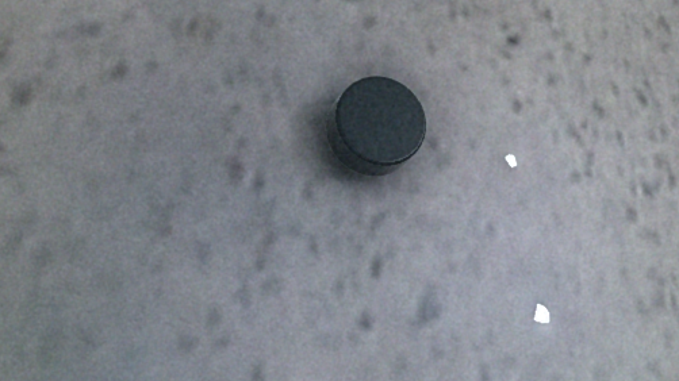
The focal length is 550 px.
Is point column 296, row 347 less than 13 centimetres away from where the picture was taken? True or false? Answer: True.
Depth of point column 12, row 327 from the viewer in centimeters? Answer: 7.2 centimetres.
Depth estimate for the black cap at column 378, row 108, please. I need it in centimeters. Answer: 8.0 centimetres.
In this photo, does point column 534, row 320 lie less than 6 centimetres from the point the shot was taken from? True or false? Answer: False.
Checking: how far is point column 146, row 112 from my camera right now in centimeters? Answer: 8.1 centimetres.
